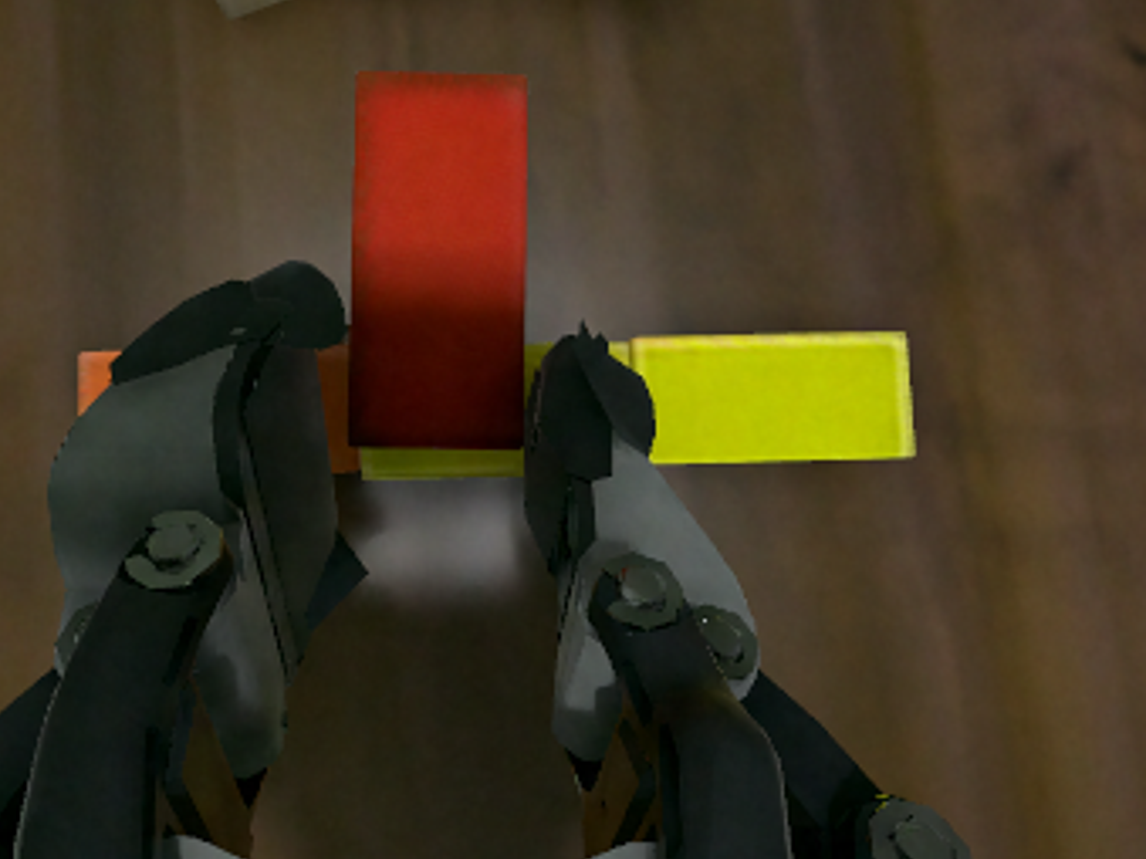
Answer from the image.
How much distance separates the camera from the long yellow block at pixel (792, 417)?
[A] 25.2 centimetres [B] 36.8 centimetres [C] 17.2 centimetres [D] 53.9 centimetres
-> C
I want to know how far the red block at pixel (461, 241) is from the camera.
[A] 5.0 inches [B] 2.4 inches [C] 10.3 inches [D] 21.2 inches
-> A
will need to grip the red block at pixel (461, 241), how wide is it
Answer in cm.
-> 2.8 centimetres
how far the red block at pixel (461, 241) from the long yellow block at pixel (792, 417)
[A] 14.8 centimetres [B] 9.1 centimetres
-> B
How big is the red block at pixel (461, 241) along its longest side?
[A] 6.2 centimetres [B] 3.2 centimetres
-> A
